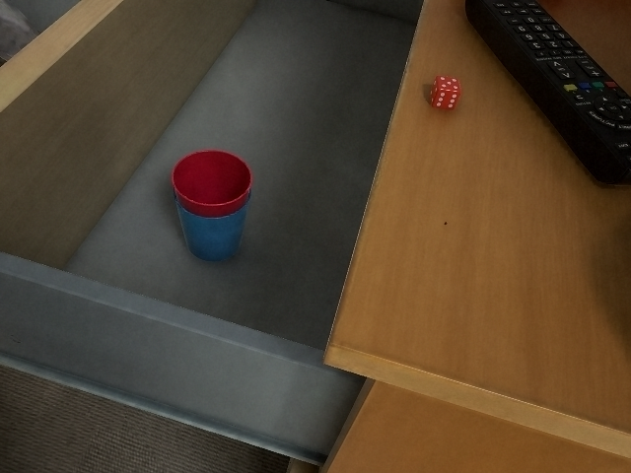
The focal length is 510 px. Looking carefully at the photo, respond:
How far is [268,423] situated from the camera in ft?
1.277

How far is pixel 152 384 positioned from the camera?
393mm

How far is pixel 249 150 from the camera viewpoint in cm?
63.8

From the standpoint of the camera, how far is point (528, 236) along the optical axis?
0.276 meters

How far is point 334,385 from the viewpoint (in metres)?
0.306

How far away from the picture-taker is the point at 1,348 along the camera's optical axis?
425 millimetres

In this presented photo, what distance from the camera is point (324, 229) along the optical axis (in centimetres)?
57.4

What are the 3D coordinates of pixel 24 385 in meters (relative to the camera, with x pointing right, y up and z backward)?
(-0.541, -0.278, -0.943)

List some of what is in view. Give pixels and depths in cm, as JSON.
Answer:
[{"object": "red cup", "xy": [204, 187], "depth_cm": 52.0}, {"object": "blue cup", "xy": [196, 229], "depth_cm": 47.6}]

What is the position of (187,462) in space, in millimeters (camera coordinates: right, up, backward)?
(-227, -402, -901)

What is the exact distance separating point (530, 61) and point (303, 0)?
0.626m

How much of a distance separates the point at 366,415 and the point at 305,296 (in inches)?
9.90

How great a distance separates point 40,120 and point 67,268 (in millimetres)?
159

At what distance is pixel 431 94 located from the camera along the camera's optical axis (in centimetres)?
34.0

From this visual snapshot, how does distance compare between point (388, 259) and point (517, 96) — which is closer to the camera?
point (388, 259)

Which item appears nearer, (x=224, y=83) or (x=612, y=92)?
(x=612, y=92)

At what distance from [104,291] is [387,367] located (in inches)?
7.22
